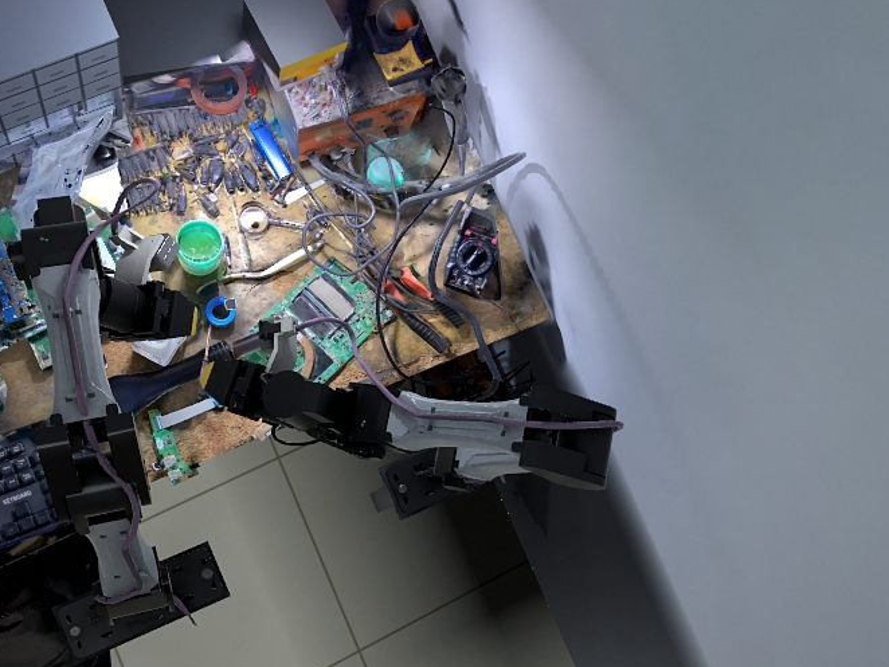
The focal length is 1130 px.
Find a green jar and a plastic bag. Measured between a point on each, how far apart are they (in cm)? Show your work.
Green jar: pixel (191, 240), depth ≈ 151.8 cm
Plastic bag: pixel (43, 163), depth ≈ 147.0 cm
Offset in the image plane ≈ 20.3 cm
Depth offset = 151.8 - 147.0 = 4.8 cm
Straight-line distance = sqrt(offset in the image plane^2 + depth offset^2) = sqrt(20.3^2 + 4.8^2) = 20.9 cm
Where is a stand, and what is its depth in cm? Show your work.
Pixel: (408, 63)
Edges: (383, 2), (415, 80)
Size in pixels = sqrt((415 - 383)^2 + (80 - 2)^2) = 84 px
Real size ≈ 10.9 cm
Distance from the camera = focal length * real size / size in pixels = 1130 * 10.9 / 84 = 146.6 cm
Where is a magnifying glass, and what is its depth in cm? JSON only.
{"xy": [255, 224], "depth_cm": 159.0}
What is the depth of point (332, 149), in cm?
159.8
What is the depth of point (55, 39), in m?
1.309
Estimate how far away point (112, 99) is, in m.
1.478
